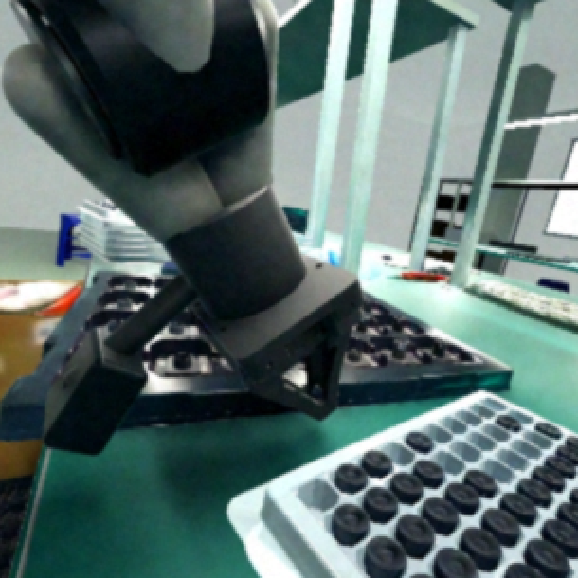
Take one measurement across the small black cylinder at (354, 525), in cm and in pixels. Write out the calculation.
Actual size ≈ 1.4 cm
Edges: (332, 525), (369, 525)
Size in pixels = 369 - 332 = 37 px
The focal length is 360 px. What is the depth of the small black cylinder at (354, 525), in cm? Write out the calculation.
Depth = focal length * actual size / size in pixels = 360 * 1.4 / 37 = 13.6 cm
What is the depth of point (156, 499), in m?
0.18
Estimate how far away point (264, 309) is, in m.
0.17
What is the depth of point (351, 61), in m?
1.22
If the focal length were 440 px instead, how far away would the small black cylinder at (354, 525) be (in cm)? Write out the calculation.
Depth = focal length * actual size / size in pixels = 440 * 1.4 / 37 = 16.6 cm
